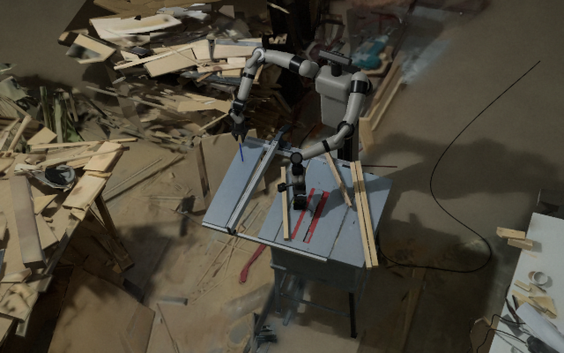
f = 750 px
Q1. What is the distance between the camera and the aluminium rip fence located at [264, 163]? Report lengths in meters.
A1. ~4.06 meters

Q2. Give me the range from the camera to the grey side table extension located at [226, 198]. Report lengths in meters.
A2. ~4.01 meters

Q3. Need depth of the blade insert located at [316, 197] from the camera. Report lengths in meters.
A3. ~3.97 meters

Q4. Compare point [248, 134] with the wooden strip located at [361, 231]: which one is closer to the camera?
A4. the wooden strip located at [361, 231]

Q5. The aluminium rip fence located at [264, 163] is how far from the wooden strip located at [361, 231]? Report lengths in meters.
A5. ~0.66 meters

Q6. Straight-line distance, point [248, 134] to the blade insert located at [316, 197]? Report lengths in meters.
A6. ~0.93 meters

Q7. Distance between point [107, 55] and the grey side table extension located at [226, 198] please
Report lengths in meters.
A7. ~1.33 meters

